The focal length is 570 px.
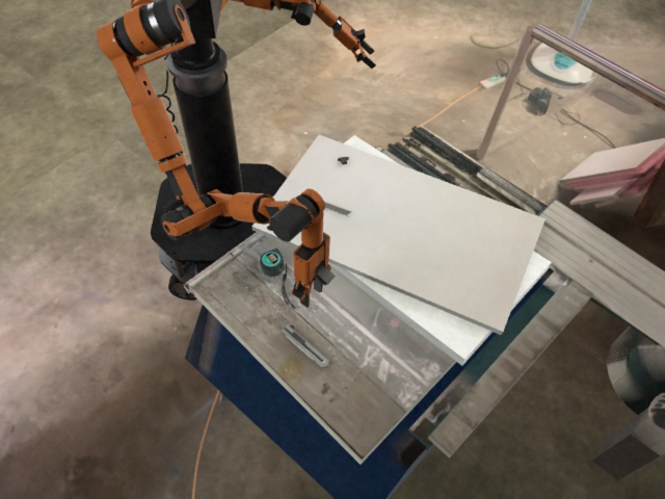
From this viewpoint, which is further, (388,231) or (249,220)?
(388,231)

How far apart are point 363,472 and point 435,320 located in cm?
41.8

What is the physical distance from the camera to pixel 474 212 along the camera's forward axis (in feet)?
5.255

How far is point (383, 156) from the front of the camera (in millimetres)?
1742

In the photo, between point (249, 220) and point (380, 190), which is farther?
point (380, 190)

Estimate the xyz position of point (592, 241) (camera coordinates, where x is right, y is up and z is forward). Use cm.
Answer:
(73.5, 2.2, 160.8)

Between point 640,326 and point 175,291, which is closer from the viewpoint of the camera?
point 640,326

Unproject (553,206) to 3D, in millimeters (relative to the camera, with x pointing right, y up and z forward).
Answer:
(651, 127, 1677)

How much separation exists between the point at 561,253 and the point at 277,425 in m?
0.921

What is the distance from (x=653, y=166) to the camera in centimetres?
246.0

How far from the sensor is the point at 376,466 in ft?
4.496

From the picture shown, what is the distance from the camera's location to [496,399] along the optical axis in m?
1.342

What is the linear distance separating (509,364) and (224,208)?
2.562ft

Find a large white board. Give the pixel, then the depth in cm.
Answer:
(420,231), 155.5 cm

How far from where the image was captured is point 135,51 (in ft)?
3.601

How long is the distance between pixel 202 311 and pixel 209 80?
25.62 inches

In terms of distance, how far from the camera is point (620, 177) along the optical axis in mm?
2530

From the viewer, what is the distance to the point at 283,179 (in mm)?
2211

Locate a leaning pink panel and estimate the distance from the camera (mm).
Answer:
(637, 176), 2462 mm
